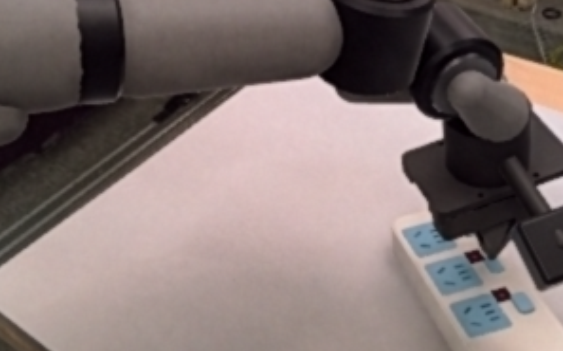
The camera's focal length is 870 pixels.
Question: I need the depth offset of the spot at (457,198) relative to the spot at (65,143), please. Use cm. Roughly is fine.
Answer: about -137 cm

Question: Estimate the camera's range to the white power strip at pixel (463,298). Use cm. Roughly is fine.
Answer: about 65 cm

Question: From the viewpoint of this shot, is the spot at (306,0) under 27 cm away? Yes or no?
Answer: no

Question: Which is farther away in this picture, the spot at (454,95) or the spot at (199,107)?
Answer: the spot at (199,107)

